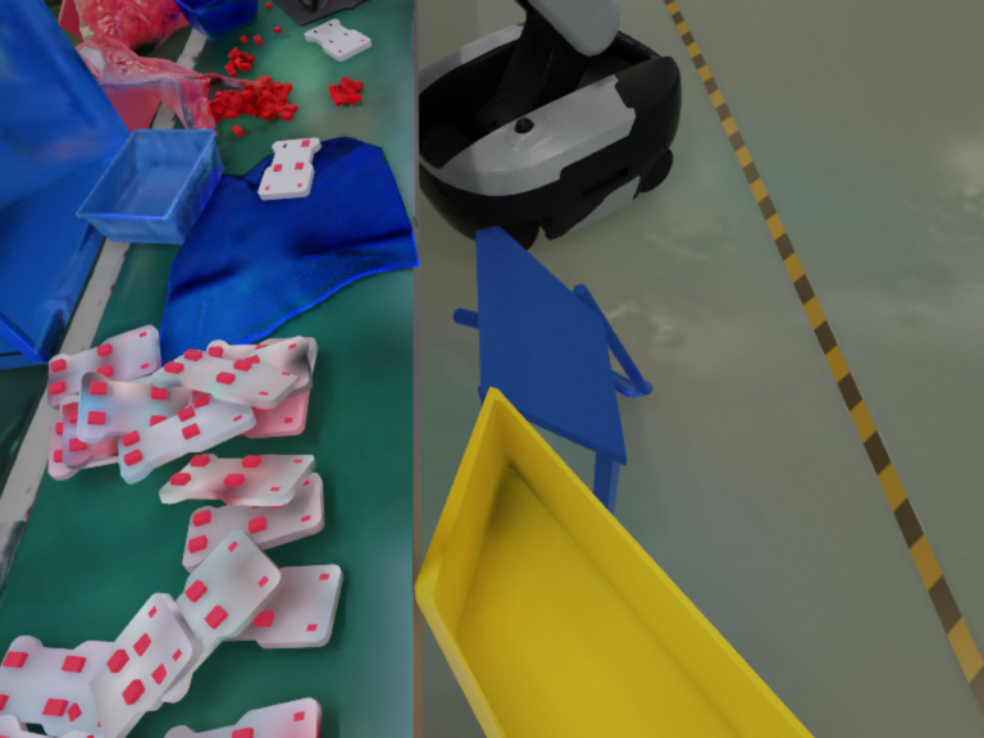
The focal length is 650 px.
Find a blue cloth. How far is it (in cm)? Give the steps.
Pixel: (349, 219)
Endpoints: (167, 288), (398, 189)
Apparent span = √((398 - 167)² + (288 - 189)²) = 251 px
Real span ≈ 32.5 cm
Depth = focal length × real span / apparent span = 650 × 32.5 / 251 = 84.2 cm
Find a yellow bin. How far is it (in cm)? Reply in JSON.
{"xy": [604, 620], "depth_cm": 66.7}
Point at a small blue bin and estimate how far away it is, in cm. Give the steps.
Pixel: (163, 176)
Endpoints: (120, 241), (197, 129)
Apparent span = √((197 - 120)² + (241 - 129)²) = 136 px
Real span ≈ 19.7 cm
Depth = focal length × real span / apparent span = 650 × 19.7 / 136 = 94.2 cm
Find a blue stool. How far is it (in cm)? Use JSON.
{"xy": [538, 370], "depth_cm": 106.9}
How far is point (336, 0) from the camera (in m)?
1.252
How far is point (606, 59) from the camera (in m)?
1.934
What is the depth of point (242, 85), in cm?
110.4
